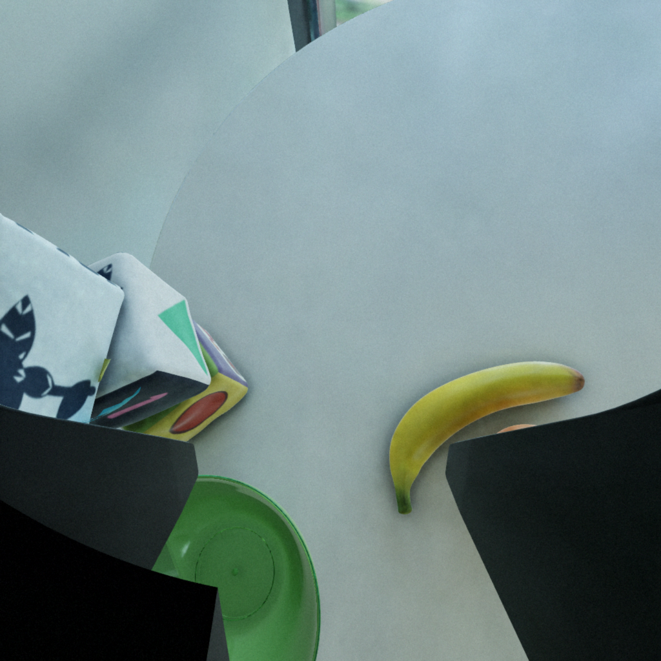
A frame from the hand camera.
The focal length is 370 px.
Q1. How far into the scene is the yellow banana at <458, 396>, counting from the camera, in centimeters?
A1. 28.8

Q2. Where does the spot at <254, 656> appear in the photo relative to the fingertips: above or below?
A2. Below.

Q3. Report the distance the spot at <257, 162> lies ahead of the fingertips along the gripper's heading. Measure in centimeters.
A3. 38.0

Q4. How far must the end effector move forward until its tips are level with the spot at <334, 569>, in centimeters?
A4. 11.5

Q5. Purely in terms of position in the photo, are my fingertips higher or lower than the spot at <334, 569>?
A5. Higher.

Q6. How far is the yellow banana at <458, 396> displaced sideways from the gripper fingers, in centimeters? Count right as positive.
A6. 10.2

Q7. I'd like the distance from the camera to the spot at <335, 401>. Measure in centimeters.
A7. 33.5

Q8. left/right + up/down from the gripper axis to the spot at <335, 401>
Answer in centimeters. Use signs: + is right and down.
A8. 0.8, 10.7

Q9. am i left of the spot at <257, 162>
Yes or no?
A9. No.

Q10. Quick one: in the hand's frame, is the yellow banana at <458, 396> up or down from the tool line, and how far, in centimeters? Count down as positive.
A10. 7.7

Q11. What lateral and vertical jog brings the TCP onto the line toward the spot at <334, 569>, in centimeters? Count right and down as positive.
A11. 0.6, 20.7

